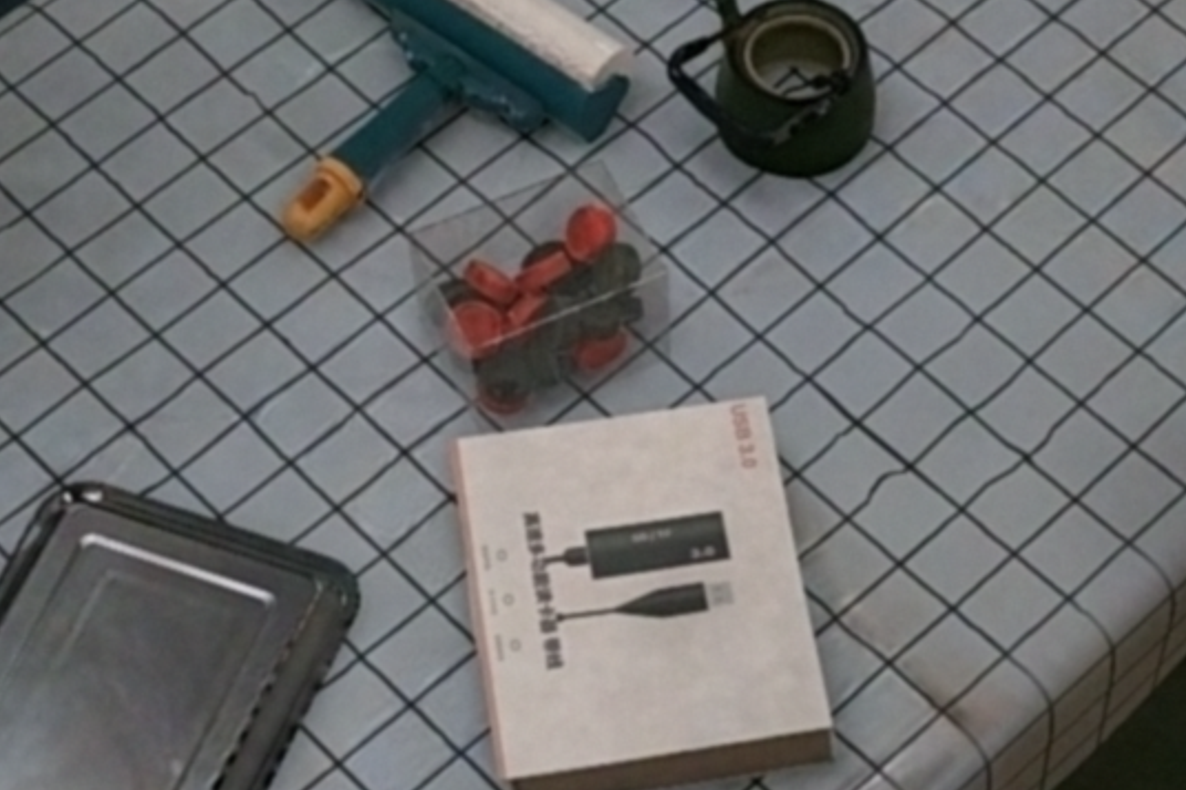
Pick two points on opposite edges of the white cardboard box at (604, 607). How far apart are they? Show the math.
Physical size ≈ 16.4 cm
Endpoints: (473, 630), (800, 575)
Apparent size = sqrt((800 - 473)^2 + (630 - 575)^2) = 332 px
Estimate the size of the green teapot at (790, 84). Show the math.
Physical size ≈ 10.5 cm
Endpoints: (717, 31), (868, 141)
Apparent size = sqrt((868 - 717)^2 + (141 - 31)^2) = 187 px
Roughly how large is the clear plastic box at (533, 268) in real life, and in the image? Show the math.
Physical size ≈ 11.2 cm
Endpoints: (504, 197), (584, 393)
Apparent size = sqrt((584 - 504)^2 + (393 - 197)^2) = 212 px
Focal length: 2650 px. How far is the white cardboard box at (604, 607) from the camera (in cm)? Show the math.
Depth = focal length * physical size / apparent size = 2650 * 16.4 / 332 = 130.9 cm
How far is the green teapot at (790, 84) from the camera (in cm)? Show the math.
Depth = focal length * physical size / apparent size = 2650 * 10.5 / 187 = 148.8 cm
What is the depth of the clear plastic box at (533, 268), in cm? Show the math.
Depth = focal length * physical size / apparent size = 2650 * 11.2 / 212 = 140.0 cm
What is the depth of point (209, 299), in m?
1.44
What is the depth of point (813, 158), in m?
1.48
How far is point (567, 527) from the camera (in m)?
1.33
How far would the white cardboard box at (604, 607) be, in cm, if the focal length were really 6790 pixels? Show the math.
Depth = focal length * physical size / apparent size = 6790 * 16.4 / 332 = 335.4 cm
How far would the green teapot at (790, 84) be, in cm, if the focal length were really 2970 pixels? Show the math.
Depth = focal length * physical size / apparent size = 2970 * 10.5 / 187 = 166.8 cm
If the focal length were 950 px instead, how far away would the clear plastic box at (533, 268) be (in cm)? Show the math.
Depth = focal length * physical size / apparent size = 950 * 11.2 / 212 = 50.2 cm
